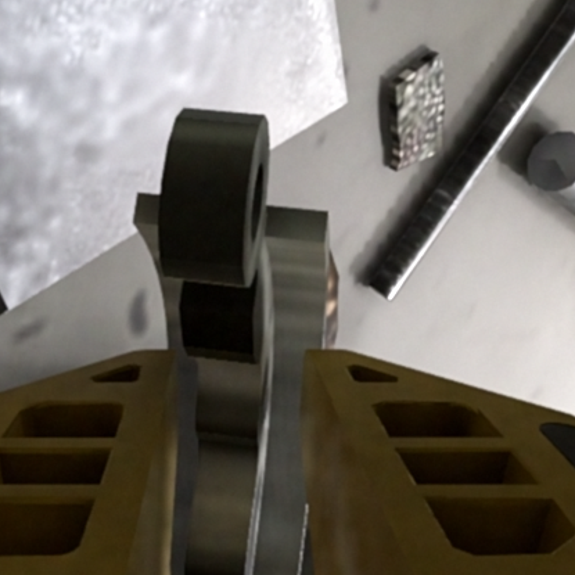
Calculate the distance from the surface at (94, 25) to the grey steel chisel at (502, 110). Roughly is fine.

18 cm

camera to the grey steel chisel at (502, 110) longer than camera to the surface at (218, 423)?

yes

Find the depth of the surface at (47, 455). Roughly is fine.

10 cm

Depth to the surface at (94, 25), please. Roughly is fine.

18 cm

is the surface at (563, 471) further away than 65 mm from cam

yes

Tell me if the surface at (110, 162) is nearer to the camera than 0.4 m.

yes

